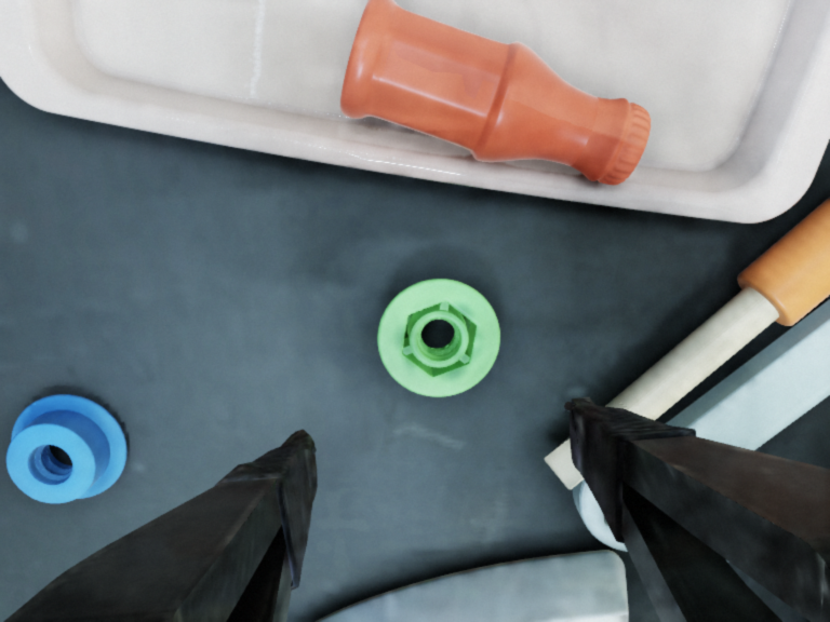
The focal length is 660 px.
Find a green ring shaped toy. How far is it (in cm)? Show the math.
Location: (400, 359)
Endpoints: (384, 364), (493, 310)
Apparent span = √((493 − 384)² + (364 − 310)²) = 122 px
Real span ≈ 3.4 cm
Distance = focal length × real span / apparent span = 660 × 3.4 / 122 = 18.4 cm
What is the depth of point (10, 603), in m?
0.216
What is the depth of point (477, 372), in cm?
18.6
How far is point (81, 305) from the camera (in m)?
0.193
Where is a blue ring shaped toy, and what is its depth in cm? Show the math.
Location: (44, 427)
Endpoints: (67, 394), (67, 502)
Apparent span = 502 − 394 = 108 px
Real span ≈ 3.1 cm
Distance = focal length × real span / apparent span = 660 × 3.1 / 108 = 18.9 cm
